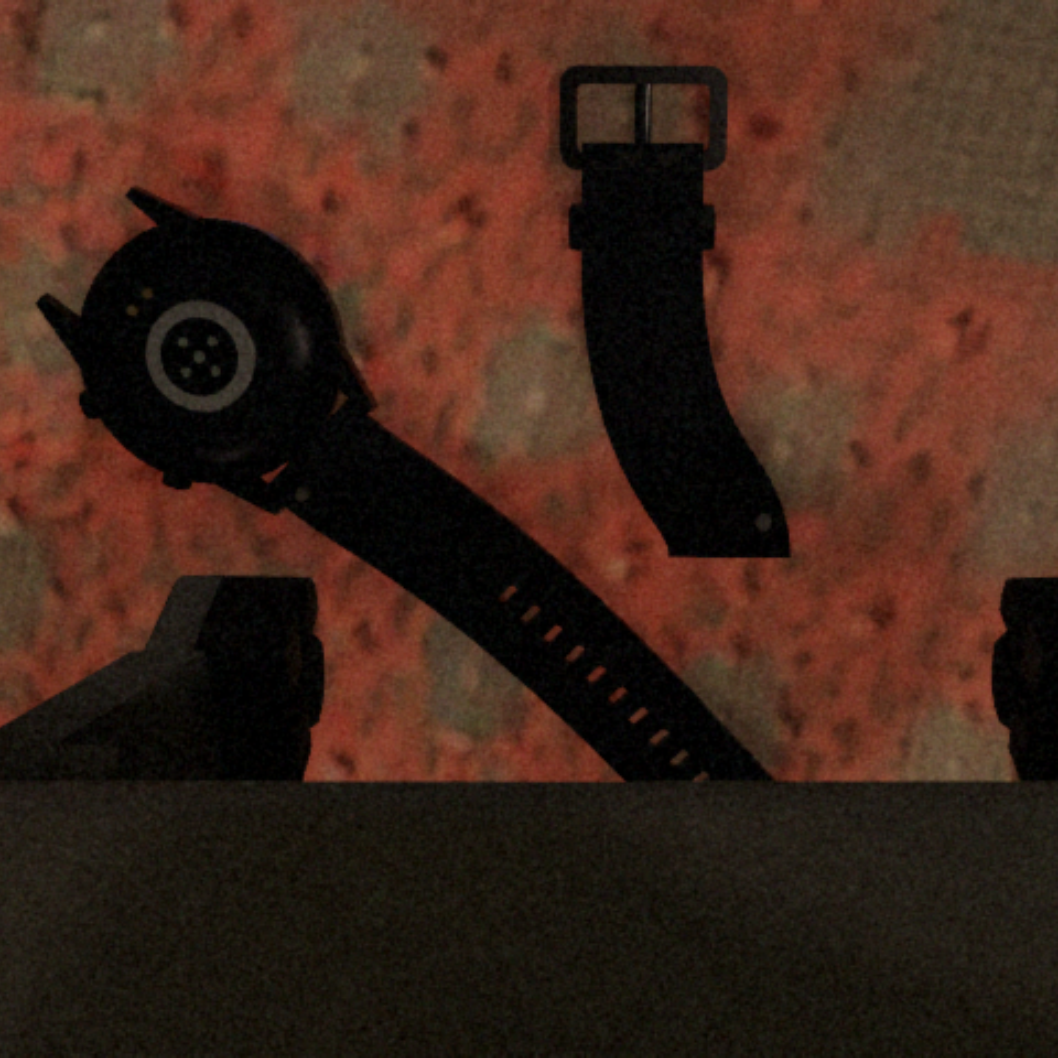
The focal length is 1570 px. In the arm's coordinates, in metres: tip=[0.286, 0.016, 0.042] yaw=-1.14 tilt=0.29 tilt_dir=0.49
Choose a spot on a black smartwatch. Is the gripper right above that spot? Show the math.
Black smartwatch: pixel (157, 362)
Going straight down, the gripper lands at: (653, 457)
Error right in the picture ≈ -0.084 m
Error up in the picture ≈ 0.019 m
Picture right, in the arm's axes = (cos(yaw), sin(yaw)) = (cos(-1.14), sin(-1.14)) = (0.418, -0.909)
Picture up, in the arm's axes = (-sin(yaw), cos(yaw)) = (0.909, 0.418)
Move = error right × picture right + error up × picture up = -0.084 × (0.418, -0.909) + 0.019 × (0.909, 0.418) = (-0.018, 0.084) m
Goal = tip + move = (0.286, 0.016) + (-0.018, 0.084) = (0.268, 0.100) m
Distance to move = √((-0.018)² + 0.084²) = 0.086 m
Lined up (within 0.02 m)? 0.086 ≥ 0.02, so no
